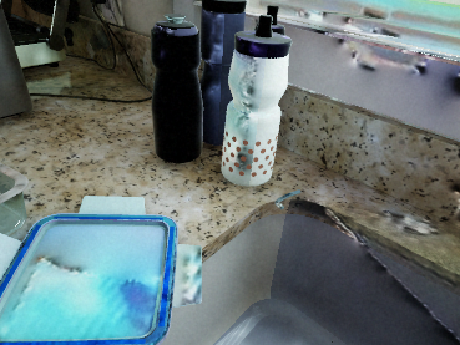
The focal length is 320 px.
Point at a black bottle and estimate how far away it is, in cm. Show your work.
Position in the image: (182, 55)
Edge pixels: (177, 36), (177, 163)
Size in the image = 163 - 36 = 127 px
Physical size ≈ 19.1 cm
Distance from the camera = focal length × physical size / size in the image = 320 × 19.1 / 127 = 48.1 cm
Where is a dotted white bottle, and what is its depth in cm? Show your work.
Position in the image: (253, 103)
Edge pixels: (245, 185), (260, 57)
Size in the image = √((260 - 245)² + (185 - 57)²) = 129 px
Physical size ≈ 18.6 cm
Distance from the camera = focal length × physical size / size in the image = 320 × 18.6 / 129 = 46.1 cm
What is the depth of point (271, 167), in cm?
50.3
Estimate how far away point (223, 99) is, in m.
0.543
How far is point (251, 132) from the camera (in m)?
0.448
